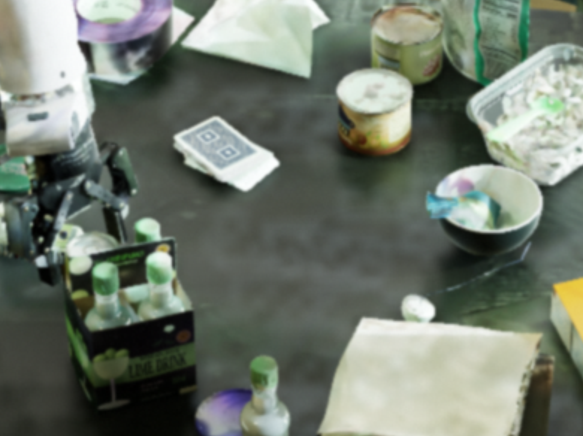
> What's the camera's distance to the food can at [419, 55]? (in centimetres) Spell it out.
three hundred fifteen centimetres
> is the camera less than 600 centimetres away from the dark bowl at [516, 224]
yes
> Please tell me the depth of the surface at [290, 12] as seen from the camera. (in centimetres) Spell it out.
three hundred twenty-three centimetres
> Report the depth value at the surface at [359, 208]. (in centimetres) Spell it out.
three hundred centimetres
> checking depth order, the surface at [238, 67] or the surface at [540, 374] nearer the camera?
the surface at [540, 374]
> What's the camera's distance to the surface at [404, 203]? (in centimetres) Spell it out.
three hundred one centimetres
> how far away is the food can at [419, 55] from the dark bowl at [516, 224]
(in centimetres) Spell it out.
thirty centimetres
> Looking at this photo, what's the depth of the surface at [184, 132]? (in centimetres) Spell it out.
three hundred eight centimetres
